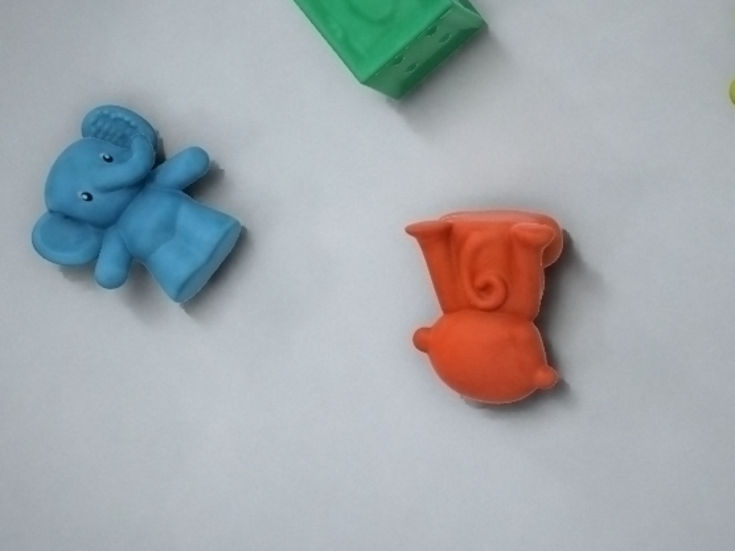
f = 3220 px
Prompt: Any idea how far the light blue toy elephant at (90, 186) is from pixel (692, 517)?
Options: 0.96 m | 0.66 m | 0.30 m | 0.45 m
Response: 0.30 m

Prompt: What's the range from the camera to the light blue toy elephant at (90, 186)?
Options: 1.43 m | 2.20 m | 0.94 m
Response: 1.43 m

Prompt: Q: distance between the orange toy at (499, 299) and pixel (571, 329)?
Options: 0.10 m | 0.05 m
Response: 0.05 m

Prompt: what depth is the orange toy at (499, 299) at
Options: 0.65 m | 1.37 m
Response: 1.37 m

